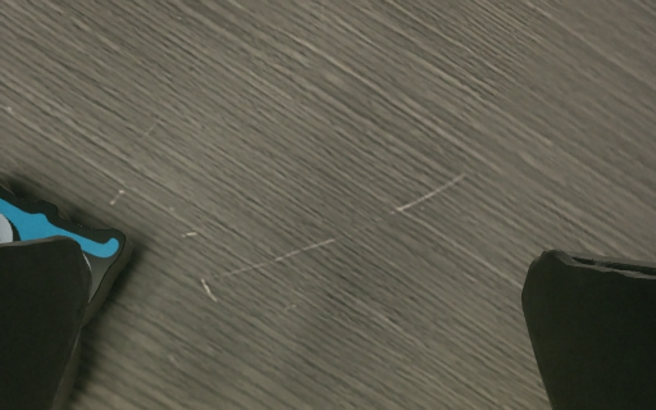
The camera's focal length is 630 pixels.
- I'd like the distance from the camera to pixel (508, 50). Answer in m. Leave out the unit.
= 0.233
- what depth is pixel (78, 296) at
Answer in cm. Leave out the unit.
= 10.3
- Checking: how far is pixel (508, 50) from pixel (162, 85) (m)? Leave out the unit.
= 0.125
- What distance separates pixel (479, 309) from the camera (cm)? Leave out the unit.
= 21.0
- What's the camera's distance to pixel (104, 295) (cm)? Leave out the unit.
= 18.4
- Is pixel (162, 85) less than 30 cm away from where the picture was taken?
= Yes.
